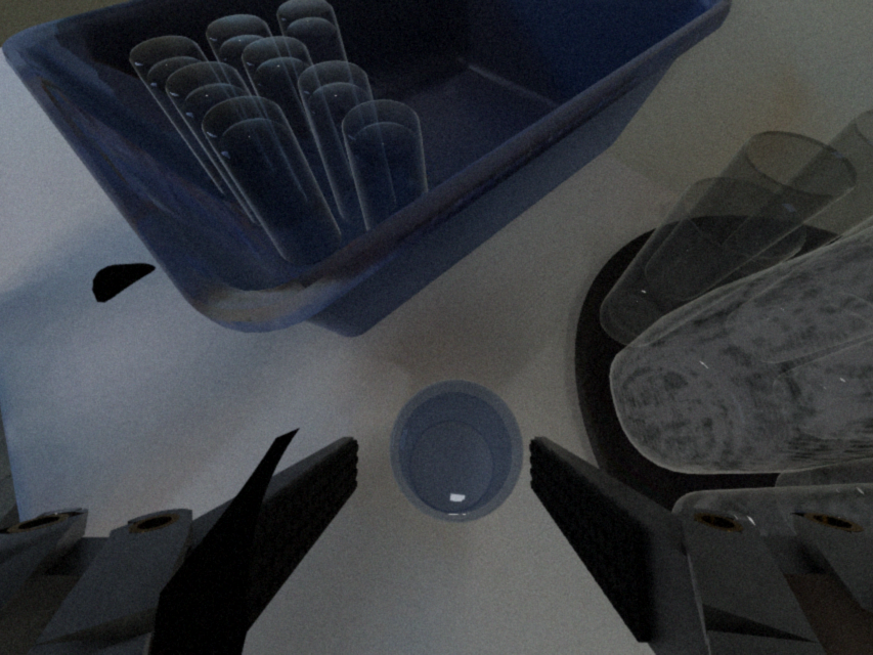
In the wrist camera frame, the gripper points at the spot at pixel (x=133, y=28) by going up.
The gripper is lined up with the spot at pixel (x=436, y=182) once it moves 0.5 inches to the left and 10.1 inches up.
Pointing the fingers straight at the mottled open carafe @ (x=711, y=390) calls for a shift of 5.2 inches to the right and 1.1 inches up.
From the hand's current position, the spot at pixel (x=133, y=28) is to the left.
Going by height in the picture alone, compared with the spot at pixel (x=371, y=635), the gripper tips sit higher.
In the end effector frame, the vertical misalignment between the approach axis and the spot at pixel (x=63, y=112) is 7.7 inches up.
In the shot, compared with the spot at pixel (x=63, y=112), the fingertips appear lower.
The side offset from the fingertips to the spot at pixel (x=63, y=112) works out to 9.3 inches to the left.
